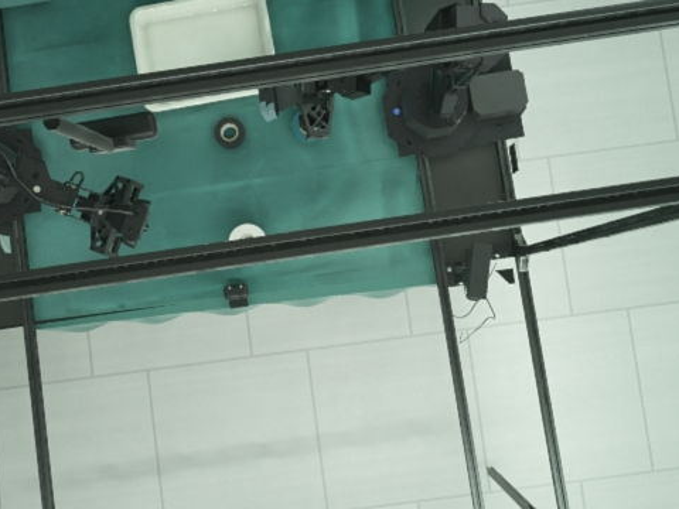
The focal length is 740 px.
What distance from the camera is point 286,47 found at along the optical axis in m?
1.615

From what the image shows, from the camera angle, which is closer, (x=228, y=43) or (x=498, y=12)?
(x=498, y=12)

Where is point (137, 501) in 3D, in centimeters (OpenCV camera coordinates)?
(-62.0, 75.9, 226.0)

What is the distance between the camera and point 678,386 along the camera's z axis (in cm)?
231.9

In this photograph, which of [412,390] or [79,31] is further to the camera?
[412,390]

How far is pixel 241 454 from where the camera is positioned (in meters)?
2.276

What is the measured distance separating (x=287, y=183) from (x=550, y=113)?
3.721ft

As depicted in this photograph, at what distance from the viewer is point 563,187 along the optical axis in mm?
2353

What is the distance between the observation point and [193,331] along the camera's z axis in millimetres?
2298

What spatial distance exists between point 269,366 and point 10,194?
3.326 ft

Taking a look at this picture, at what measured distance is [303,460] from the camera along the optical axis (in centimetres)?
227.9

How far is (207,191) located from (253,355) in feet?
2.750

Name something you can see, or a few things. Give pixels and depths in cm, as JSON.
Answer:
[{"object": "black tape", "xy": [219, 126], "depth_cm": 157.9}]

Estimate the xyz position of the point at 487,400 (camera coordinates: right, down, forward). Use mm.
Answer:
(454, 451, 2304)

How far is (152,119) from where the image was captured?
77.2 cm

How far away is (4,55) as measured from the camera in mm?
1596

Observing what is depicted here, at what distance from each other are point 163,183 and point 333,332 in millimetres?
896

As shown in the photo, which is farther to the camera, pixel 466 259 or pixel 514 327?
pixel 514 327
